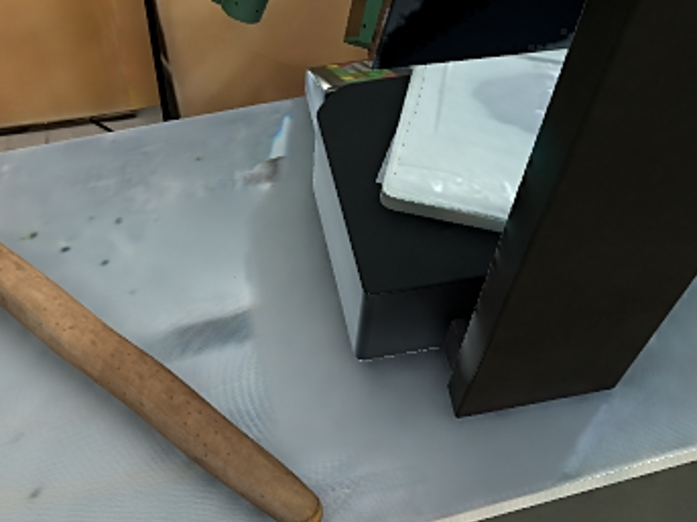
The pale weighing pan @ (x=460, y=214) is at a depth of 0.731 meters.
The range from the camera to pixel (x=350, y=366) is 0.791 meters.
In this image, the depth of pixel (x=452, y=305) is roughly 0.740 meters.
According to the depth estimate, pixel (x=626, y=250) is 0.575 meters from the camera.
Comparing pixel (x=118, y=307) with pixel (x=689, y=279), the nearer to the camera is pixel (x=689, y=279).
